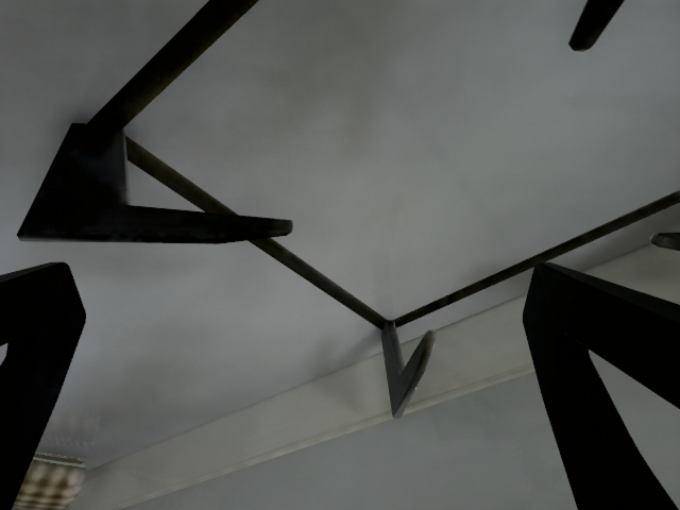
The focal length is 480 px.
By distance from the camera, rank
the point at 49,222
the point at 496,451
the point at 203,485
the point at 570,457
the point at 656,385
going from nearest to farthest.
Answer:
the point at 656,385 → the point at 570,457 → the point at 49,222 → the point at 496,451 → the point at 203,485

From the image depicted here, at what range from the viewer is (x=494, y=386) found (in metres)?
0.290

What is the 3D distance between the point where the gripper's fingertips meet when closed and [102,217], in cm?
9.4

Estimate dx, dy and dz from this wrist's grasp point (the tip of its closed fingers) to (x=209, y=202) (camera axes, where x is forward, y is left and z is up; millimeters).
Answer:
(125, 53, 31)

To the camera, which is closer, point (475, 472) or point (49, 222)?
point (49, 222)

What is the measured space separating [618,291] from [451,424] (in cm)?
24.8

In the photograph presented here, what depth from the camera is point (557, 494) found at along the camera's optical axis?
243mm

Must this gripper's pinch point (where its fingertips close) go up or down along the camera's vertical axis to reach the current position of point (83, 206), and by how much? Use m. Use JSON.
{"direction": "up", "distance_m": 0.023}

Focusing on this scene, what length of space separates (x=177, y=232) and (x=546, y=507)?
0.226 meters

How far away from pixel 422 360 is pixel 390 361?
60 mm

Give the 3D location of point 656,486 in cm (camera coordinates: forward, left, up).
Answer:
(7.1, -4.7, -3.4)

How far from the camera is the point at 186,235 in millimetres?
156

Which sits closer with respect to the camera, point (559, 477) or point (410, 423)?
point (559, 477)

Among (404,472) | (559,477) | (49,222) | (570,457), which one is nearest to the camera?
(570,457)

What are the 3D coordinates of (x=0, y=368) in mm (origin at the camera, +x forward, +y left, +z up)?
(82, 58, -19)

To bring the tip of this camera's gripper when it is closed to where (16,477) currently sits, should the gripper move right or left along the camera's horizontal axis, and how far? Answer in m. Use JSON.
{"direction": "left", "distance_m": 0.046}

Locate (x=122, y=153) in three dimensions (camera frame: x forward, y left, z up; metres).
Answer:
(0.177, 0.080, 0.038)

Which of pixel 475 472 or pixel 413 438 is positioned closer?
pixel 475 472

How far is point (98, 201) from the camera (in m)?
0.160

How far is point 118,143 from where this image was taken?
0.179 m

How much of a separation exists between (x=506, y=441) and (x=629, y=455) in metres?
0.217

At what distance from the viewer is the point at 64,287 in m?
0.091

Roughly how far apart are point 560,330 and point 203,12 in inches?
5.69

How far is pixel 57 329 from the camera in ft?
0.291

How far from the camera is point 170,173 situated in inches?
8.11

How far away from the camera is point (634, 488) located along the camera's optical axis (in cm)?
7.0

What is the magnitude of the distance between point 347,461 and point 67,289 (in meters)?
0.275
